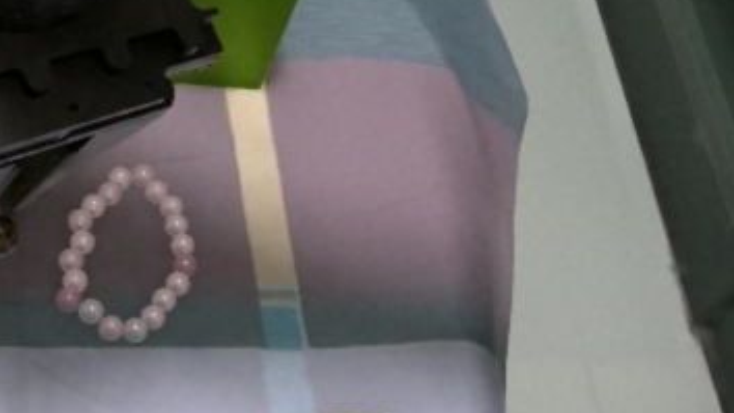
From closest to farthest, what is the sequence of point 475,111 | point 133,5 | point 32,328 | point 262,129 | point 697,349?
point 133,5 → point 32,328 → point 262,129 → point 475,111 → point 697,349

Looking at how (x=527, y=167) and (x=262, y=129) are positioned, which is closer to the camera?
(x=262, y=129)

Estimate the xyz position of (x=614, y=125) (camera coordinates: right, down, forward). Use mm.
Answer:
(238, -78, 1233)

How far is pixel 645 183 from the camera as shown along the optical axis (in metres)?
1.204

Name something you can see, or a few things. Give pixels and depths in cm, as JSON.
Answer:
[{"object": "pink bead bracelet", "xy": [115, 177], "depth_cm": 44.5}]

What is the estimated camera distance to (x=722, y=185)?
111.4cm

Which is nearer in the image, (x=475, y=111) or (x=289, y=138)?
(x=289, y=138)

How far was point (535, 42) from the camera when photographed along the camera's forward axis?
1.255 m

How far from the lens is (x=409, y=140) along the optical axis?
50.5cm

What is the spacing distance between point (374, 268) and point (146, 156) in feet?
0.295

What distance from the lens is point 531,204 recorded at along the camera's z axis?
1130 mm

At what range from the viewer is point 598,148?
3.954ft

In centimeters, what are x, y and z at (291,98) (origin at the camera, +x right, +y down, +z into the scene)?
(-2.9, -4.1, 49.9)

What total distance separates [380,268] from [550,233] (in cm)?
66.9

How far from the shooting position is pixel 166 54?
0.323 m

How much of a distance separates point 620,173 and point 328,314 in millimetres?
791

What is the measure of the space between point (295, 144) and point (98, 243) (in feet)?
0.290

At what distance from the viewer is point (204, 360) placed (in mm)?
424
